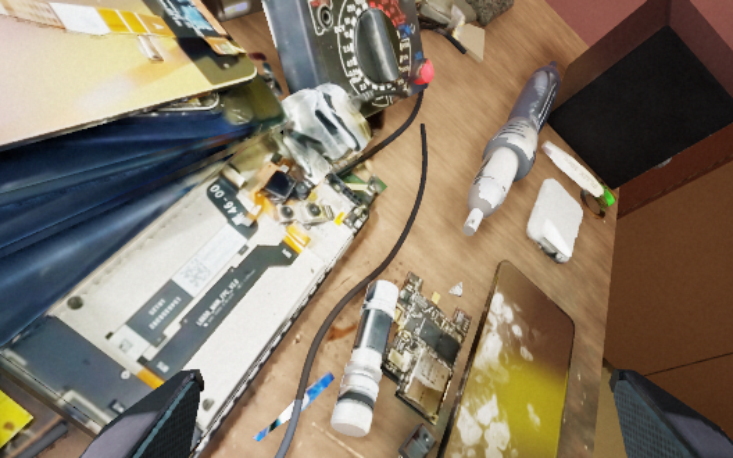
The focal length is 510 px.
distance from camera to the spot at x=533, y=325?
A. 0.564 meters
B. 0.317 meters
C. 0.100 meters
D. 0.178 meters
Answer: B. 0.317 meters
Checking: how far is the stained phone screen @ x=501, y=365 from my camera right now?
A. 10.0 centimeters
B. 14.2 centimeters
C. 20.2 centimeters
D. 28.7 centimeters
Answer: D. 28.7 centimeters
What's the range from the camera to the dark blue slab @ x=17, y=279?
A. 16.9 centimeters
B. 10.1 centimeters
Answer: A. 16.9 centimeters
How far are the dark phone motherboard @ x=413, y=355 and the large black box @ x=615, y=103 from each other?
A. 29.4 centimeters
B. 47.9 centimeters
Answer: A. 29.4 centimeters
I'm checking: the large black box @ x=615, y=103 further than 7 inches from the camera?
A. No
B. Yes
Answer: B. Yes
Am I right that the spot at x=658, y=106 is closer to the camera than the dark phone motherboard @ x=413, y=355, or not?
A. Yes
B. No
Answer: B. No
